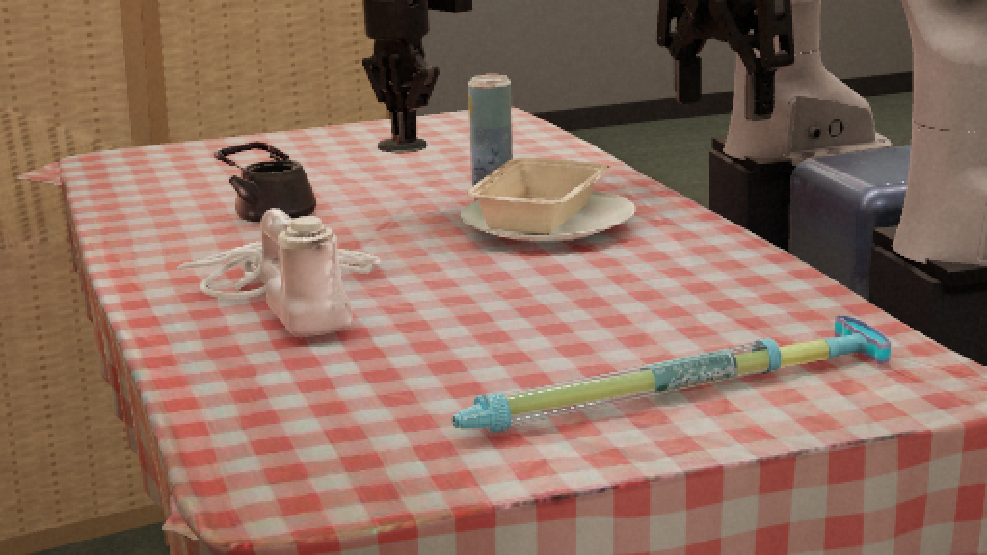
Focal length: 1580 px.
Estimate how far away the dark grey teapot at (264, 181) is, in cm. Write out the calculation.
Actual size: about 8.8 cm
Edges: (237, 192), (302, 167)
Apparent size = sqrt((302 - 237)^2 + (192 - 167)^2) = 70 px
Depth = focal length * actual size / apparent size = 1580 * 8.8 / 70 = 198.6 cm
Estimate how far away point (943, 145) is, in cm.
161.5
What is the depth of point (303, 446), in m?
1.283
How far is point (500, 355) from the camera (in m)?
1.464
